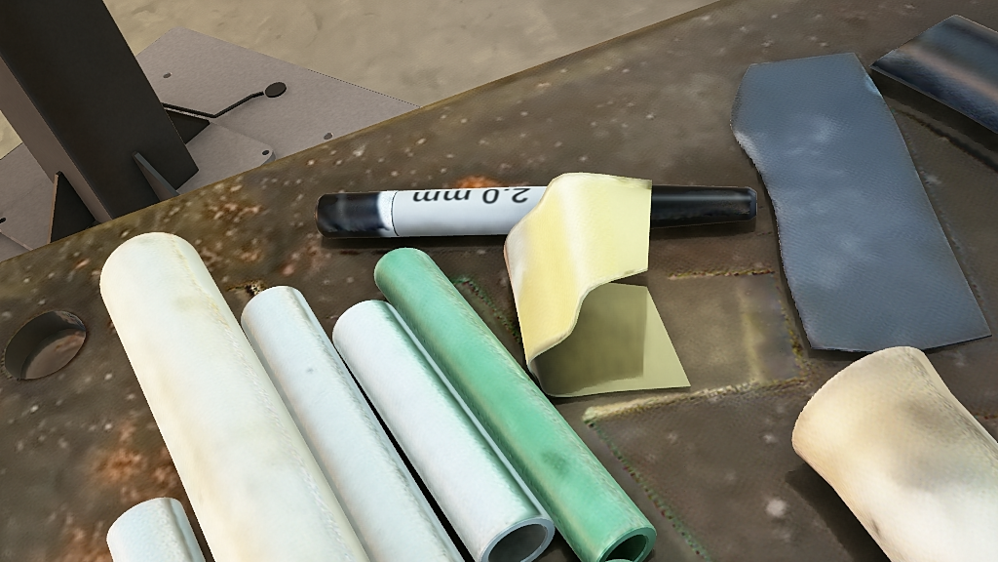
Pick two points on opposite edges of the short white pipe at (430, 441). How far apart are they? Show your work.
Real size ~ 2.1 cm
Opposite edges: (408, 458), (471, 411)
Apparent size = sqrt((471 - 408)**2 + (458 - 411)**2) = 79 px
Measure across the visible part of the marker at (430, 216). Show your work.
Real size ~ 1.5 cm
Opposite edges: (430, 190), (431, 236)
Apparent size = sqrt((431 - 430)**2 + (236 - 190)**2) = 46 px
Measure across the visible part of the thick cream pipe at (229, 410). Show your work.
Real size ~ 3.2 cm
Opposite edges: (166, 445), (274, 386)
Apparent size = sqrt((274 - 166)**2 + (445 - 386)**2) = 123 px
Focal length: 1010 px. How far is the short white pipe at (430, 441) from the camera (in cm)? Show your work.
Distance = focal length * real size / apparent size = 1010 * 2.1 / 79 = 26.8 cm
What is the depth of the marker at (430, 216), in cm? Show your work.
Distance = focal length * real size / apparent size = 1010 * 1.5 / 46 = 32.9 cm
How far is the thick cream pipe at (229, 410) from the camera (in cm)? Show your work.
Distance = focal length * real size / apparent size = 1010 * 3.2 / 123 = 26.3 cm
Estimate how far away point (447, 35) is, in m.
1.81
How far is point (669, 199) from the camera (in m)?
0.31
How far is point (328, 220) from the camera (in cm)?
34.2
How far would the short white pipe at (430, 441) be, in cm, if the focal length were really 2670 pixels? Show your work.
Distance = focal length * real size / apparent size = 2670 * 2.1 / 79 = 71.0 cm
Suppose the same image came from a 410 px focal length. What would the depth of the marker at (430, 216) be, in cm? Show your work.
Distance = focal length * real size / apparent size = 410 * 1.5 / 46 = 13.4 cm
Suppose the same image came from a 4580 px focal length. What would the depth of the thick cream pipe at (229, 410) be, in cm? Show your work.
Distance = focal length * real size / apparent size = 4580 * 3.2 / 123 = 119.2 cm
